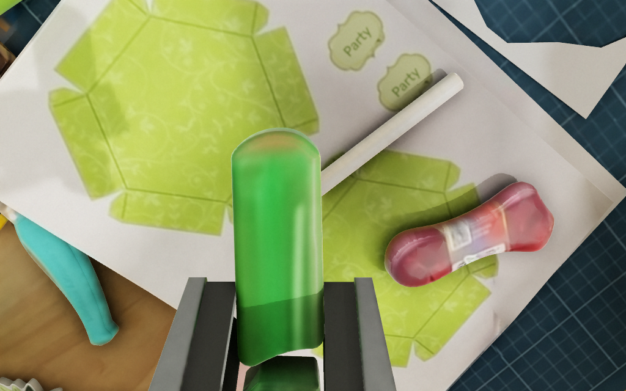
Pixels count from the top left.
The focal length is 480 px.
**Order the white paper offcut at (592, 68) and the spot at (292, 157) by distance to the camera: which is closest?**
the spot at (292, 157)

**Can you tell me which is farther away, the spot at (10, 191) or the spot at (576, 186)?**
the spot at (576, 186)

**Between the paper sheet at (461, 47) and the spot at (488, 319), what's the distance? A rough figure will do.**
6 inches

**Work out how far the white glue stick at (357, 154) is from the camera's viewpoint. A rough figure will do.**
10 inches

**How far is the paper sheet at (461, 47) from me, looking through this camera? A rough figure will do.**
11 inches

